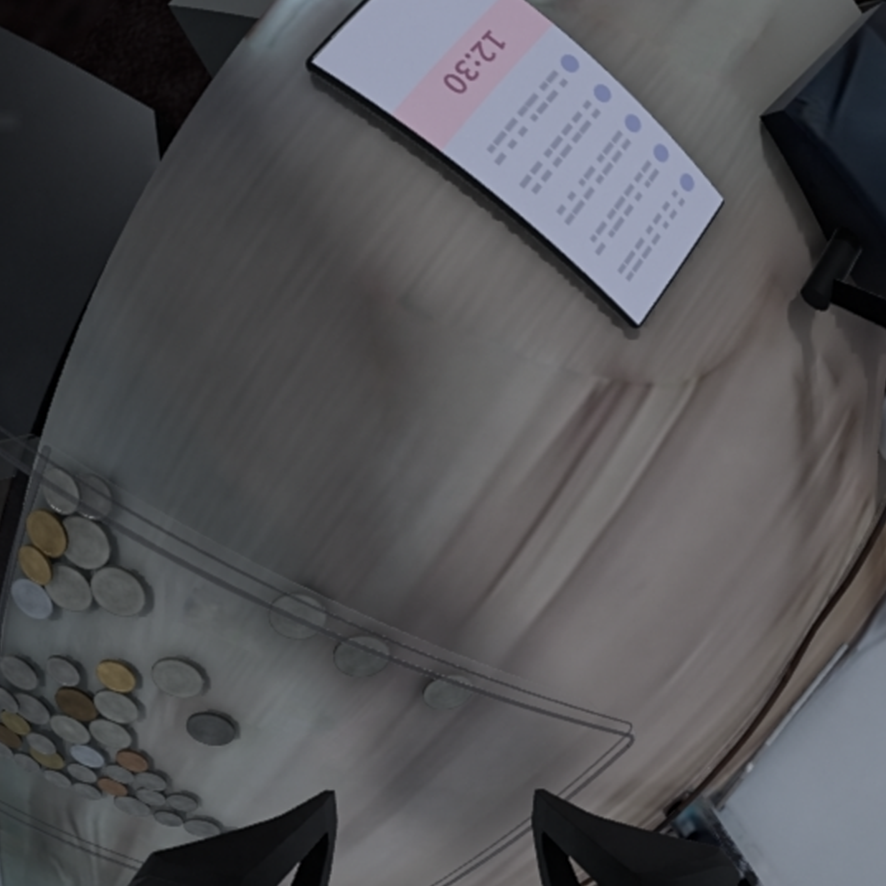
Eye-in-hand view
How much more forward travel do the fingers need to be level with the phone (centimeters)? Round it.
1 centimetre.
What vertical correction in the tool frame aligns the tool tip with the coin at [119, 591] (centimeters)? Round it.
Up 5 centimetres.
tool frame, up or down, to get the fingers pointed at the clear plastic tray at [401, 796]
You'd move down.
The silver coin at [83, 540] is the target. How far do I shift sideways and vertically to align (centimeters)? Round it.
Left 14 centimetres, then up 7 centimetres.
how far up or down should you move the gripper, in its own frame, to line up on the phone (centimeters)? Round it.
Up 22 centimetres.
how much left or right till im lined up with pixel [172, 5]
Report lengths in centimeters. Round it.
Left 15 centimetres.
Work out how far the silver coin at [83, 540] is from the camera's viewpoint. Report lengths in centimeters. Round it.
17 centimetres.
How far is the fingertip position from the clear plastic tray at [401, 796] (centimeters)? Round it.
17 centimetres.
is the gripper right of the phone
No.
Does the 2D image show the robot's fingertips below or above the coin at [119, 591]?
In the 2D image, the robot's fingertips are below the coin at [119, 591].
